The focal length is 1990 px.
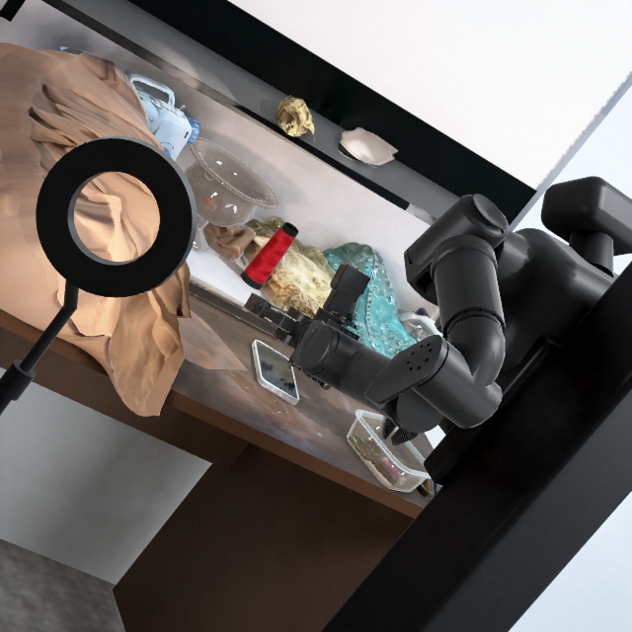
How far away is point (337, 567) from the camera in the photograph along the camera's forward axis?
3.58m

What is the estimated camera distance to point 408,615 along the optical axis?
2.84 m

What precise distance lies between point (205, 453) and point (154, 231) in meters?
0.99

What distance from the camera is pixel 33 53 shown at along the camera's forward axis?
10.179 ft

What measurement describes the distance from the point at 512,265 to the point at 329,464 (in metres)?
0.55

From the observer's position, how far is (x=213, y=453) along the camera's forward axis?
3.96 m

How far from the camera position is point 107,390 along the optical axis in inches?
149.71

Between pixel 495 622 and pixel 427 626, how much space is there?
10.8 centimetres

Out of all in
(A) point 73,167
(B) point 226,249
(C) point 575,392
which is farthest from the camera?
(B) point 226,249

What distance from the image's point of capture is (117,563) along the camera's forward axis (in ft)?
13.61

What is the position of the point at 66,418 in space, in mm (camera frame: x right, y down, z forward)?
(-491, 201, 3913)

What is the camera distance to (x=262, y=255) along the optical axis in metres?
3.50

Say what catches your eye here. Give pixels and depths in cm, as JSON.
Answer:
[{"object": "red thread cone", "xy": [264, 263], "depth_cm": 349.6}, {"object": "white-edged phone", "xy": [273, 378], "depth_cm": 331.1}]

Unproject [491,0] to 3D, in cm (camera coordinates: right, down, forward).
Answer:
(32.5, -58.5, 368.5)

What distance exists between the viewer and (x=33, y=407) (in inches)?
152.60

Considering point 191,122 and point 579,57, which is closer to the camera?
point 191,122

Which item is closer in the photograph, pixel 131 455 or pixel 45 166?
pixel 45 166

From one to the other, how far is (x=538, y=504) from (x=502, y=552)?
0.296ft
